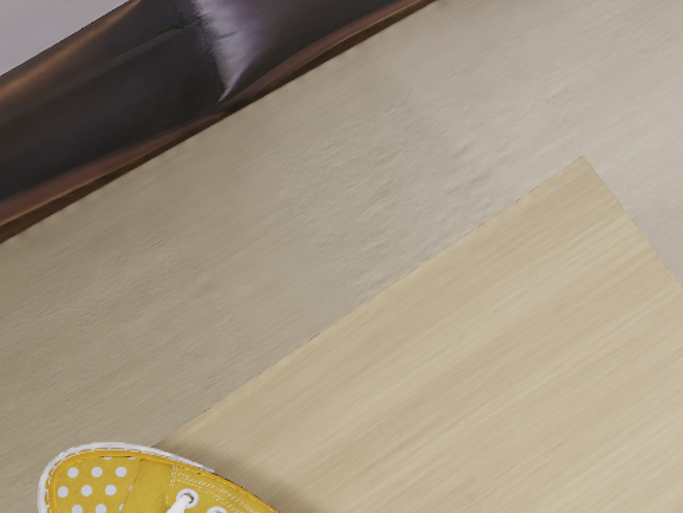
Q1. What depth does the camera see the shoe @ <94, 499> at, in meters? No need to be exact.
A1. 1.4

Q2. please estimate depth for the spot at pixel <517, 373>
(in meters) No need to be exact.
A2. 1.5

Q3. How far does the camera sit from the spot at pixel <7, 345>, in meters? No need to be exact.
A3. 1.7

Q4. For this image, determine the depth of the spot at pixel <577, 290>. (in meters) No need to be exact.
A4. 1.5

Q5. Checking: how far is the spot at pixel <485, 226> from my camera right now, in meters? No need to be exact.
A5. 1.5

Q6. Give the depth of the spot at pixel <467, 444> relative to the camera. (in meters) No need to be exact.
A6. 1.5

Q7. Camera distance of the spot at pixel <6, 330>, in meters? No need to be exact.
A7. 1.7

